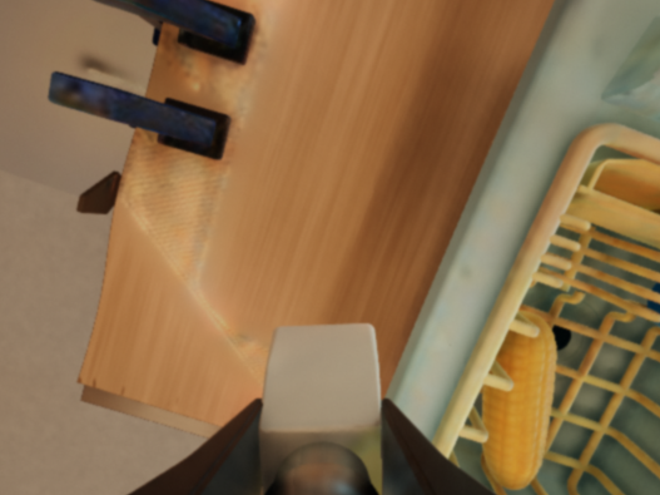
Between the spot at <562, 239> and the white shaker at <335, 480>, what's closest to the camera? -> the white shaker at <335, 480>
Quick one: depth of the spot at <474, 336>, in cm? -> 17.4 cm
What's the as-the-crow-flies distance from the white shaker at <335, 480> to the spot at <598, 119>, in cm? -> 15.6 cm
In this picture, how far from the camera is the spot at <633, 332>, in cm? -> 22.9 cm
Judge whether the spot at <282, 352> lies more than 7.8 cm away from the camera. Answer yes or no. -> yes
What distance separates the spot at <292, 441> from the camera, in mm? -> 94 mm
